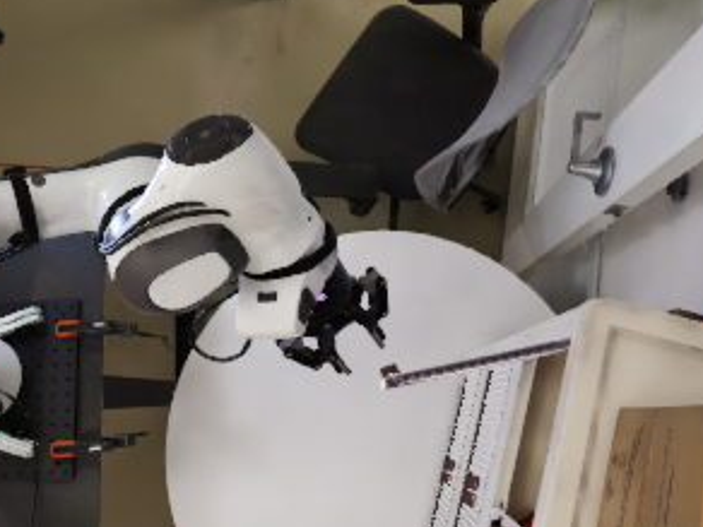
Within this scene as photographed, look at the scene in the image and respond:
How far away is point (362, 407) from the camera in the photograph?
4.769 ft

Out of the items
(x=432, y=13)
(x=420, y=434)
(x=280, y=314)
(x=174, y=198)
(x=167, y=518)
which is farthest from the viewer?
(x=432, y=13)

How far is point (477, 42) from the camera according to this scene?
6.270 feet

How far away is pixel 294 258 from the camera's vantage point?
60.7 centimetres

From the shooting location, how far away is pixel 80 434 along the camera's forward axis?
1188 millimetres

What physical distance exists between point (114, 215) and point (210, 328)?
0.929m

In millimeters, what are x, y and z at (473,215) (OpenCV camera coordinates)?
(399, -161, 2273)

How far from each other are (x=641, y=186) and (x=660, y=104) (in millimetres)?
136

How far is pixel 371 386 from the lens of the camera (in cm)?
146.2

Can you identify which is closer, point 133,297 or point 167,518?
point 133,297

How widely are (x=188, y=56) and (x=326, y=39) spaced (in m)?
0.482

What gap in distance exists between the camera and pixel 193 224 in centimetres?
55.1

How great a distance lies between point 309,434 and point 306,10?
158.5 cm

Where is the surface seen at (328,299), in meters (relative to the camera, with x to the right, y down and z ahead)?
(-0.023, 0.034, 0.665)

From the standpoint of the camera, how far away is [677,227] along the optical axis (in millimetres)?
1256

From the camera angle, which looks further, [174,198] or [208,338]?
[208,338]

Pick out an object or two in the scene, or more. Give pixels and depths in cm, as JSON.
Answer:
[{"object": "brown cardboard box", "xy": [629, 494], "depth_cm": 56.2}, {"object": "office chair", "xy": [446, 102], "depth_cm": 184.3}]

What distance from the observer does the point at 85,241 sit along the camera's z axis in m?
1.251
